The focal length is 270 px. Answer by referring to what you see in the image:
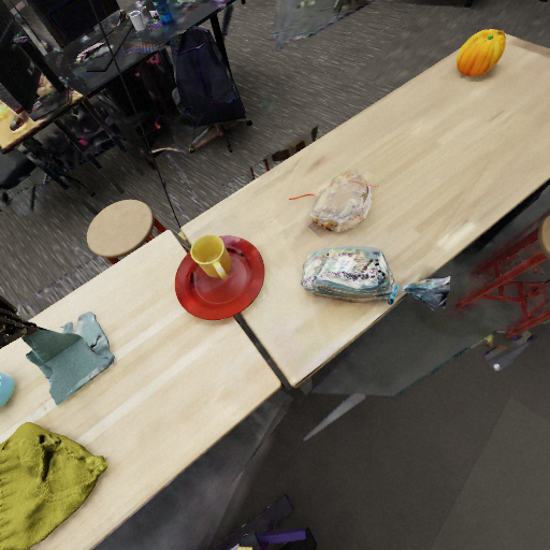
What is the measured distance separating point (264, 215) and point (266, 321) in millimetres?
348

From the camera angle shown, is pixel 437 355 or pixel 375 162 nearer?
pixel 375 162

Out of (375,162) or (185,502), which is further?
(185,502)

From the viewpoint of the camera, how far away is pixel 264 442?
4.637 ft

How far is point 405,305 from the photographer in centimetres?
162.3

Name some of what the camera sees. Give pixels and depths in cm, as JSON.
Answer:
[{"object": "light blue cloth", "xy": [76, 358], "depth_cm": 68.7}, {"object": "yellow mug", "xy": [210, 249], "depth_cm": 77.9}, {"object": "red stool", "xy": [539, 234], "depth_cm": 103.7}, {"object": "bread bag", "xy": [368, 278], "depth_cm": 61.2}, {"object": "red plate", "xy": [205, 297], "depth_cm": 75.7}, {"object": "yellow-orange ribbed fruit", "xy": [490, 52], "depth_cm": 93.4}]

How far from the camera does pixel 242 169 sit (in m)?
2.295

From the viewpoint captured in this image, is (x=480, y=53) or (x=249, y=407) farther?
(x=480, y=53)

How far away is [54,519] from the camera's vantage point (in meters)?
0.565

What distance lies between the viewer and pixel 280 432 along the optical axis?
142.3cm

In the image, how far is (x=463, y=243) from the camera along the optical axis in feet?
2.416

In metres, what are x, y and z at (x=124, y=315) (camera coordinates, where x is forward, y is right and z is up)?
(0.770, -0.428, -0.114)

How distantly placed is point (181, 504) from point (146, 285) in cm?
123.2

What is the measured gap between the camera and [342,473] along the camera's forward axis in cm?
131.5

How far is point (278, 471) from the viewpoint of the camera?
135.2 centimetres

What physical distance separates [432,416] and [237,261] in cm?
130.4

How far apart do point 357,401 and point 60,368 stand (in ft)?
4.289

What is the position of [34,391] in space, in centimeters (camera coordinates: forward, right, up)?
(70.4, -62.2, -30.2)
